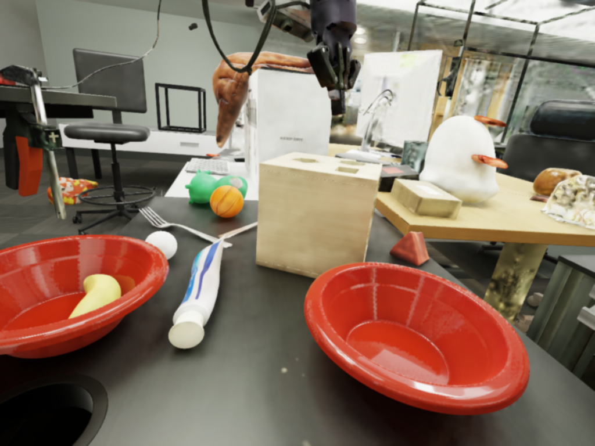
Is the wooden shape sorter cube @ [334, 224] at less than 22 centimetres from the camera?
no
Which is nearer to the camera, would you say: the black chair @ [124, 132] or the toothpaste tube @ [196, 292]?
the toothpaste tube
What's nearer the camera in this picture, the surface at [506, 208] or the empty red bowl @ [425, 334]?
the empty red bowl @ [425, 334]
